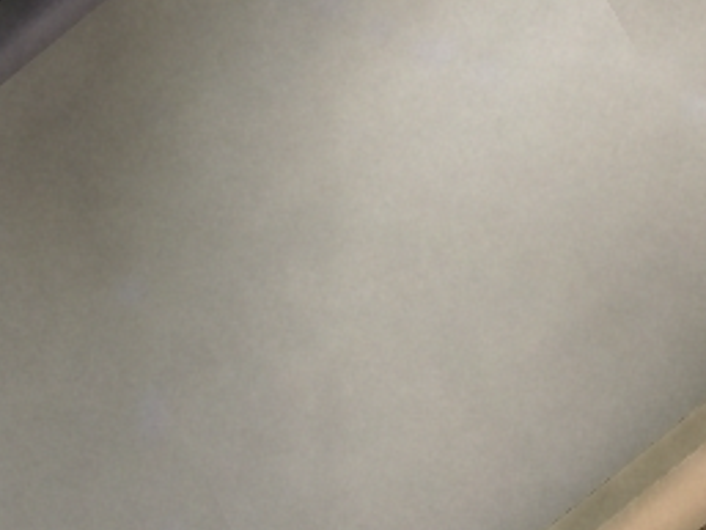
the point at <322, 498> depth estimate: 15.3 inches
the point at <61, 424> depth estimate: 16.2 inches
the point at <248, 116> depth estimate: 17.3 inches
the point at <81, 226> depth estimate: 17.2 inches
